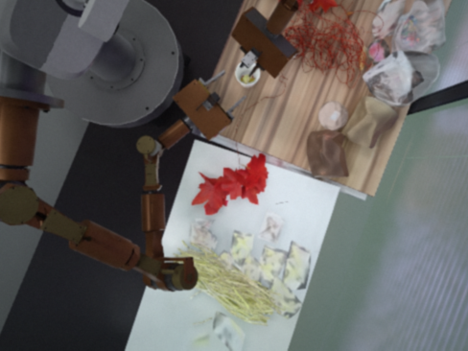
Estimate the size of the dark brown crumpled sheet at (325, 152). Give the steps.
Real size ≈ 14.2 cm
Edge pixels: (323, 130), (329, 178)
Size in the image = √((329 − 323)² + (178 − 130)²) = 48 px
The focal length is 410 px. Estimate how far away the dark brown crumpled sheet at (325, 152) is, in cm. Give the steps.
Distance from the camera = focal length × real size / size in the image = 410 × 14.2 / 48 = 121.3 cm
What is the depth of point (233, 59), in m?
1.233
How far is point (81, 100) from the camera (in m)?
1.623
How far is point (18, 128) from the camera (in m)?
0.767
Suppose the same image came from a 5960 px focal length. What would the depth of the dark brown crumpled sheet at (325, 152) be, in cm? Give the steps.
Distance from the camera = focal length × real size / size in the image = 5960 × 14.2 / 48 = 1763.2 cm
